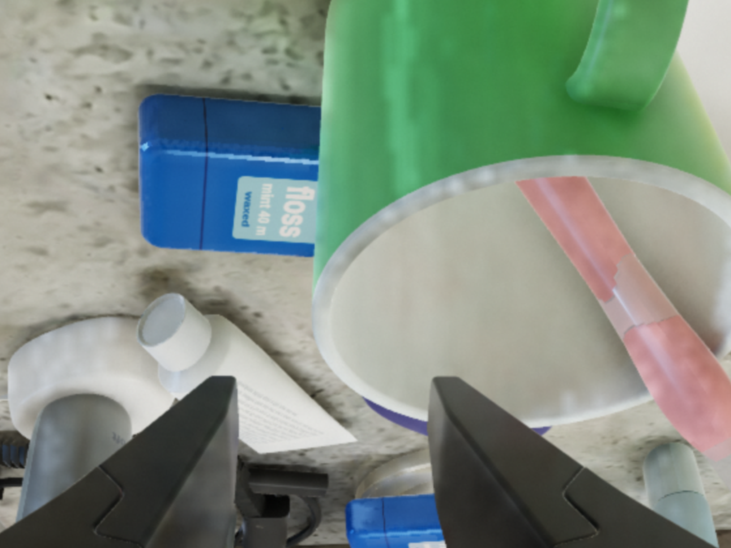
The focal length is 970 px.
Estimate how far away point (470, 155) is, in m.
0.142
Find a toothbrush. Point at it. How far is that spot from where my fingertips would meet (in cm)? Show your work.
Where the fingertips would meet: pixel (333, 395), depth ≈ 14.5 cm
Toothbrush: pixel (671, 368), depth ≈ 17.0 cm
Ahead = object depth - fingertip depth = 17.0 - 14.5 = 2.5 cm
Right of the fingertips ≈ 6.0 cm
Down from the fingertips ≈ -0.2 cm
Distance = sqrt(ahead^2 + right^2 + down^2) = sqrt(2.5^2 + 6.0^2 + (-0.2)^2) = 6.5 cm
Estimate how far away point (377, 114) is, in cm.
16.2
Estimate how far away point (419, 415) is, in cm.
19.3
